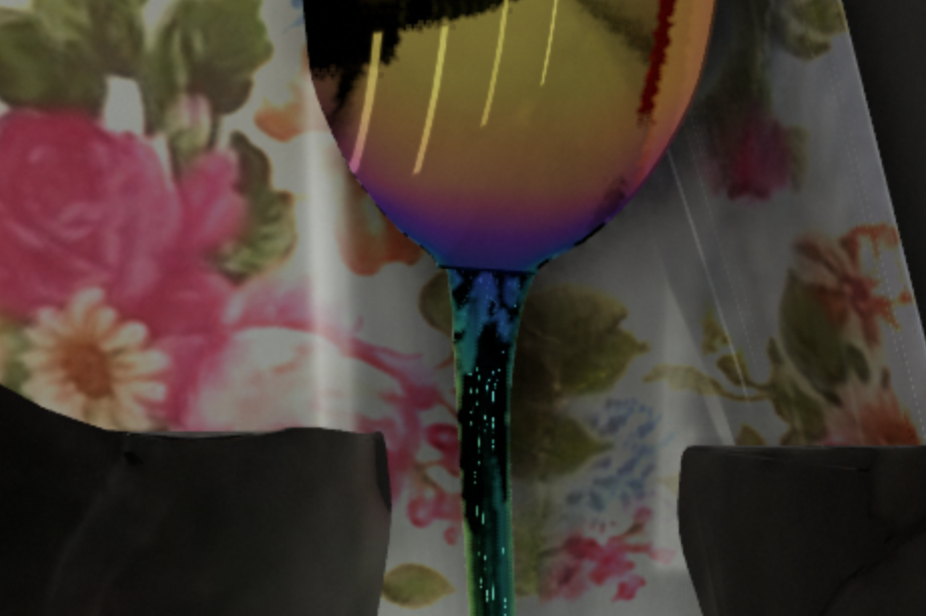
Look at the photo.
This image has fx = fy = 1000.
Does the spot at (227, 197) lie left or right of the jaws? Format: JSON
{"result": "left"}
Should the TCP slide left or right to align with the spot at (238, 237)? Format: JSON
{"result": "left"}
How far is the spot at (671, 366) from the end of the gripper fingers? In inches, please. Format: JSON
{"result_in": 0.8}
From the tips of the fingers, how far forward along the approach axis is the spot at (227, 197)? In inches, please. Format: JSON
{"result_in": 0.8}
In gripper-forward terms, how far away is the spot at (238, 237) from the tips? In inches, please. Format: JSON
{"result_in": 0.7}
